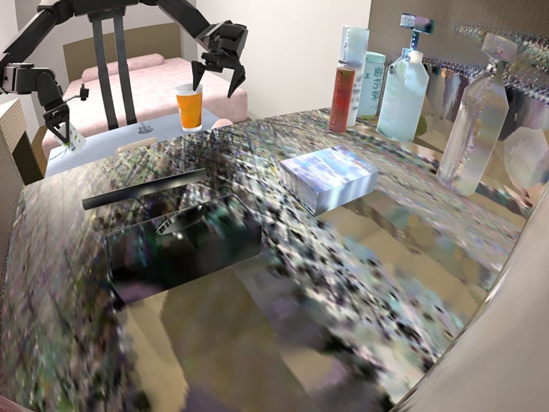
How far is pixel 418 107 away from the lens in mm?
276

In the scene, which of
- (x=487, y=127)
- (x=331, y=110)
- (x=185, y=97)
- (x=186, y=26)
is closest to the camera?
(x=487, y=127)

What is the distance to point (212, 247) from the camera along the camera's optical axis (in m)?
0.136

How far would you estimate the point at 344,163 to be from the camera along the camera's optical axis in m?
0.209

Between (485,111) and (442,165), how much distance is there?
0.069m

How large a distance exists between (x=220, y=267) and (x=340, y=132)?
0.221m

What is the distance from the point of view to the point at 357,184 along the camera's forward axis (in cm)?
19.8

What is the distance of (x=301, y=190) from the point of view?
0.194 m

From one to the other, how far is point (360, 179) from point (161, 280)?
5.75 inches

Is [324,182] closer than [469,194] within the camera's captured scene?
Yes

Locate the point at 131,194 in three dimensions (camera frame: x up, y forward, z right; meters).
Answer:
(0.008, 0.185, -0.102)

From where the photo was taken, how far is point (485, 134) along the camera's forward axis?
7.26 inches

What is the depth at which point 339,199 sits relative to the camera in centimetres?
19.6

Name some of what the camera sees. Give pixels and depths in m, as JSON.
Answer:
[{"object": "clear bottle", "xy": [463, 171], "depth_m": 0.211}, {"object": "pump bottle", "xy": [402, 116], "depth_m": 0.282}, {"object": "small blue box", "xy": [351, 180], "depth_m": 0.192}, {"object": "orange paper cup", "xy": [194, 122], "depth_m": 0.797}, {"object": "red bottle", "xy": [342, 82], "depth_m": 0.270}]

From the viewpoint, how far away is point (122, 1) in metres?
0.762

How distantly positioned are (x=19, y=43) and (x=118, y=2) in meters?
0.398

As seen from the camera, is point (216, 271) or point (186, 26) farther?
point (186, 26)

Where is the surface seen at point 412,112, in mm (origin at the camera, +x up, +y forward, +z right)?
(104, 277, 152)
